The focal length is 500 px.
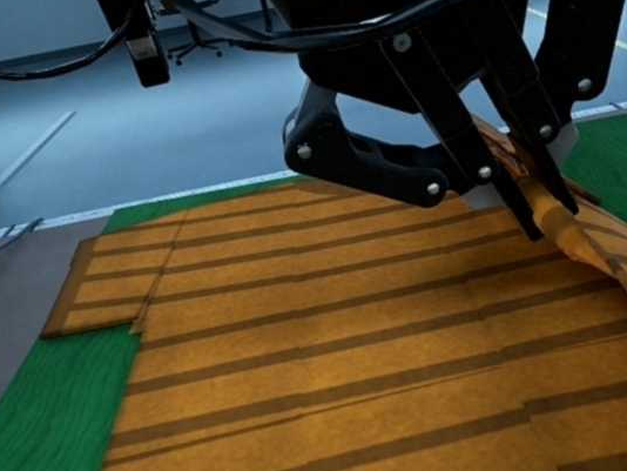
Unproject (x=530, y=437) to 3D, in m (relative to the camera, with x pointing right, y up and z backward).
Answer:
(0.077, -0.071, -0.180)

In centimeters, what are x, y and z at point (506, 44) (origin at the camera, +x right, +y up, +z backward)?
(5.8, 5.8, -14.5)

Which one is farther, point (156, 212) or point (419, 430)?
point (156, 212)

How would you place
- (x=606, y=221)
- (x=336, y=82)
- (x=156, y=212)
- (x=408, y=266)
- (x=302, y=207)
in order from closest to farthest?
(x=336, y=82) → (x=606, y=221) → (x=408, y=266) → (x=302, y=207) → (x=156, y=212)

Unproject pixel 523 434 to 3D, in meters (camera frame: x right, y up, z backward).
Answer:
(0.075, -0.070, -0.181)

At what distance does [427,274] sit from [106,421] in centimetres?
16.4

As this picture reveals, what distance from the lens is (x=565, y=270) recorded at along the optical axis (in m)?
0.242

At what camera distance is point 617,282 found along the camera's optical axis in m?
0.229

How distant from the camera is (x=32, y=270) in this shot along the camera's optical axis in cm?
50.7

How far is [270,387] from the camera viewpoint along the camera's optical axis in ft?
0.734

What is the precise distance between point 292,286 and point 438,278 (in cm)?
7.8

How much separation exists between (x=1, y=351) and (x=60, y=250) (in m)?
0.138

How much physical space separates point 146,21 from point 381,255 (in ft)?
0.739

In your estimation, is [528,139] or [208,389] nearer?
[528,139]

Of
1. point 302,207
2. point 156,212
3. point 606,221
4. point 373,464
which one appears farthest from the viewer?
point 156,212

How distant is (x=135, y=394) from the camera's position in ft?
0.778

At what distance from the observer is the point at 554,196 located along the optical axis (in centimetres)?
18.4

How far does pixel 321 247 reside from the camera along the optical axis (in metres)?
0.301

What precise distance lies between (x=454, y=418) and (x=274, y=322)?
0.100m

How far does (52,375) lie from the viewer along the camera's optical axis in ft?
0.872

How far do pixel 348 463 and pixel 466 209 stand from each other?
0.561 feet

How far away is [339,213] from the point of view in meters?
0.328

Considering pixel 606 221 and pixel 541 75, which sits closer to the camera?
pixel 541 75
